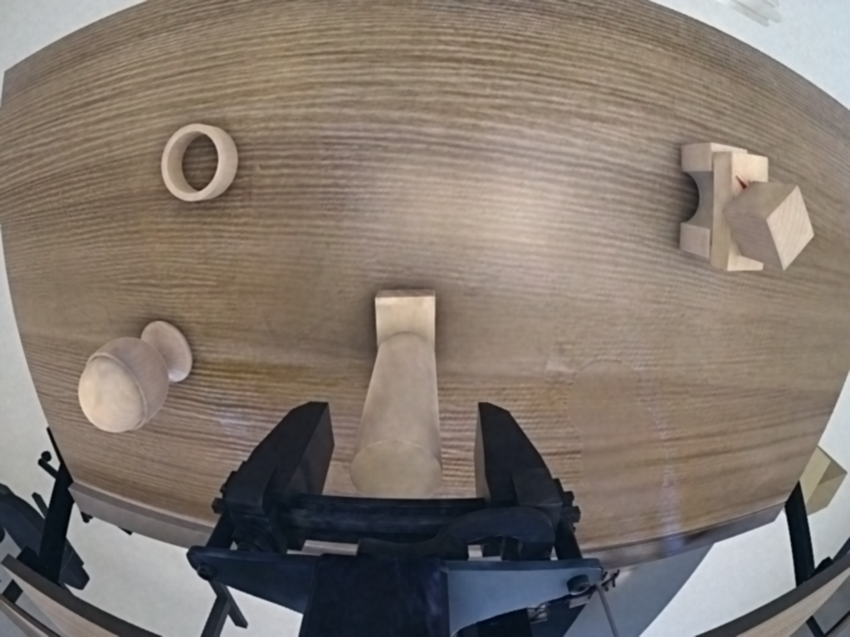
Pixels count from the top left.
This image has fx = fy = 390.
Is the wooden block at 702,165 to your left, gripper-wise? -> No.
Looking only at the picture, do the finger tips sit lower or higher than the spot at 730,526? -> Higher.
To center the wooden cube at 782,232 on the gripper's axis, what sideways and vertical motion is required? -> Right: 16.3 centimetres, up: 7.8 centimetres.
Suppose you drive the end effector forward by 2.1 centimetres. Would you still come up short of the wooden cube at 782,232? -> No.
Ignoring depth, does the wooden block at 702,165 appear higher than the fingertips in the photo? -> Yes.
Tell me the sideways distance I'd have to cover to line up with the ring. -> Left: 12.6 centimetres.
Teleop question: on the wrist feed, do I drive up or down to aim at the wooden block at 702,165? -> Up.
